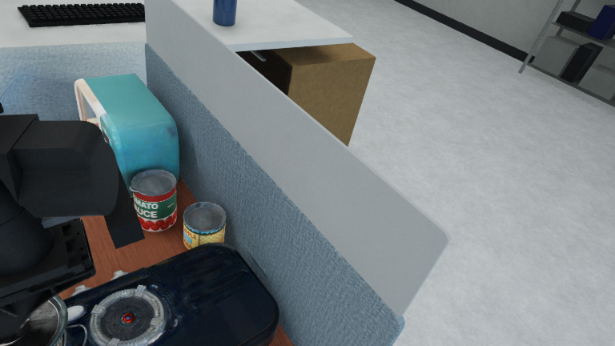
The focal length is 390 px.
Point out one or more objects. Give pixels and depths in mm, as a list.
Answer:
- tomato sauce can [159, 212]: 613 mm
- computer keyboard [95, 11]: 1174 mm

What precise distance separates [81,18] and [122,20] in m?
0.11

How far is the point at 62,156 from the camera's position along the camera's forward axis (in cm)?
26.3

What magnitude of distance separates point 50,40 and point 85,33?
100mm

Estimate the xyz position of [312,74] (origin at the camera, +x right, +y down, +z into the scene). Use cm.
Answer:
(2.1, -40.2, 158.6)

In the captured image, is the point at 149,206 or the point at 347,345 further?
the point at 149,206

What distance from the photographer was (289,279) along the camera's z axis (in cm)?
52.1

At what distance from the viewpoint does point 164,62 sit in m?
0.69

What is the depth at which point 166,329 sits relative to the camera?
18.70 inches

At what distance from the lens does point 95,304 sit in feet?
1.58

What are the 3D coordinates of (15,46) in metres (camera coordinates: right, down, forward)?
(-0.723, -0.314, 0.959)

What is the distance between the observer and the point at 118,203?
0.35 meters

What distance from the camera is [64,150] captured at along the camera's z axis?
260mm

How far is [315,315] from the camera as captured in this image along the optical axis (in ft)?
1.61

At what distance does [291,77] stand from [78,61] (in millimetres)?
829

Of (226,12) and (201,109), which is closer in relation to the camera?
(201,109)

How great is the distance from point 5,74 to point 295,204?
680 millimetres

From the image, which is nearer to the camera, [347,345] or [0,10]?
[347,345]
